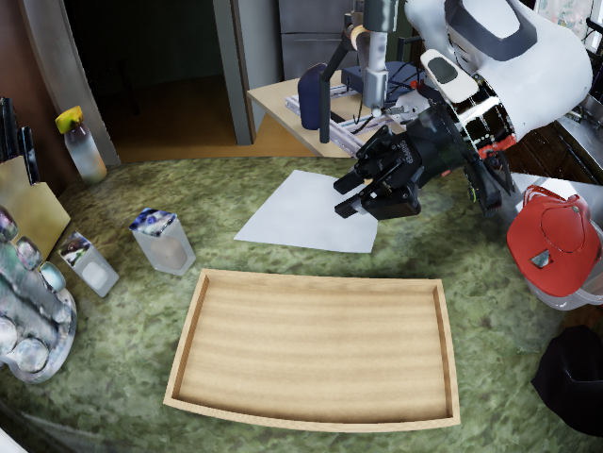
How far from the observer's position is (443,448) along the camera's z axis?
0.724ft

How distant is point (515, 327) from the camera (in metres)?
0.303

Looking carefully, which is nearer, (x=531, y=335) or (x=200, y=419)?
(x=200, y=419)

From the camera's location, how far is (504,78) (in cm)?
20.8

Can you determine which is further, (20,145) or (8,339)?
(20,145)

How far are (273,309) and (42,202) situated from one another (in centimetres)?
48.5

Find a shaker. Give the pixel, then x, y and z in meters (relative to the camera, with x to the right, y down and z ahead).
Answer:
[170, 255], at (-0.171, 0.037, 0.353)

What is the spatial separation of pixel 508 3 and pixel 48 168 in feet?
2.868

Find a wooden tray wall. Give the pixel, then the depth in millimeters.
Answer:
(399, 426), 227 millimeters

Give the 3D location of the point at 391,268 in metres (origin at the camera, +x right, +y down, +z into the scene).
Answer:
(0.123, 0.057, 0.384)

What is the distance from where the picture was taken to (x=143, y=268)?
1.311ft

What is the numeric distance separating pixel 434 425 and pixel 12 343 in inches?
18.65

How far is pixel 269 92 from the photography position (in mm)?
1058

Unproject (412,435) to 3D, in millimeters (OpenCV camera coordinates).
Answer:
(116, 219, 237)

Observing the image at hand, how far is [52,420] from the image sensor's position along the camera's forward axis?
8.91 inches

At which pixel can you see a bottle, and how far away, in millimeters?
[96, 169], 544 millimeters

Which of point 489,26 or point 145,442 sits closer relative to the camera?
point 489,26

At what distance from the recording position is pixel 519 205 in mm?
457

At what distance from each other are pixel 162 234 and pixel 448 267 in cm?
38.5

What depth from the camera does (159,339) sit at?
0.323m
